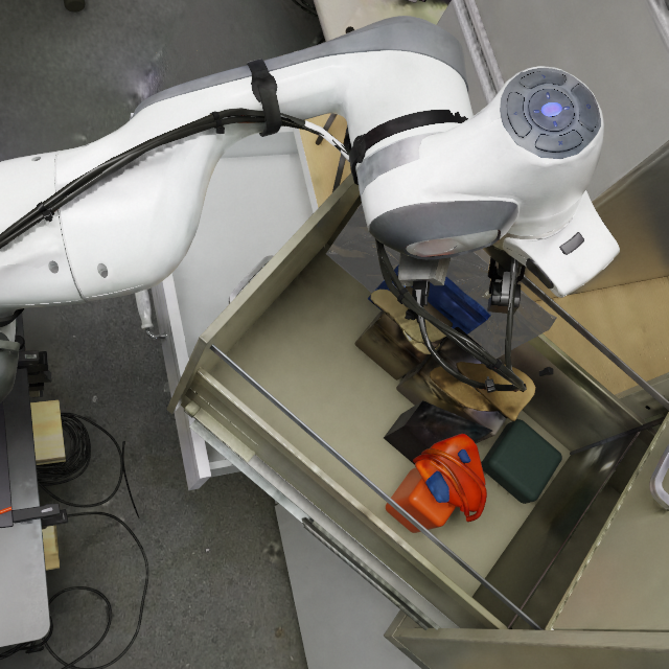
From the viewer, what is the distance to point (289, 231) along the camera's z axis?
4.924 ft

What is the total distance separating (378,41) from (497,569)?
0.739 m

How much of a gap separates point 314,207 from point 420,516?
584 millimetres

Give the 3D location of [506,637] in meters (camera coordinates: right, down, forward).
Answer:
(0.176, 0.310, 0.858)

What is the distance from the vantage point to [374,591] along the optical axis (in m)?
1.431

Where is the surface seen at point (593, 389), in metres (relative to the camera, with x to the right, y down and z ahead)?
(0.329, 0.070, 1.065)

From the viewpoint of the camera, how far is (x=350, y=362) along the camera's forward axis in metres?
1.156

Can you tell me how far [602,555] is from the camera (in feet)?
2.658

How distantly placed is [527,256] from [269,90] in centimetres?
24.9

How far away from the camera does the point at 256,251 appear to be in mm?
1470

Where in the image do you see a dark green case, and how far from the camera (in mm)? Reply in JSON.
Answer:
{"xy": [522, 476], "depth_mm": 1133}

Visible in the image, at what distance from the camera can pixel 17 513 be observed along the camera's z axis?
1.212 metres

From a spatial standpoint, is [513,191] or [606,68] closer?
[513,191]

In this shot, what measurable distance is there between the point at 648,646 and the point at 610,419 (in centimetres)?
48.0

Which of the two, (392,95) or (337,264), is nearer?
(392,95)

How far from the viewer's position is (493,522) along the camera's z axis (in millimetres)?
1143

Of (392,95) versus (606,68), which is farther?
(606,68)

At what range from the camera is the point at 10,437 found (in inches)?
50.60
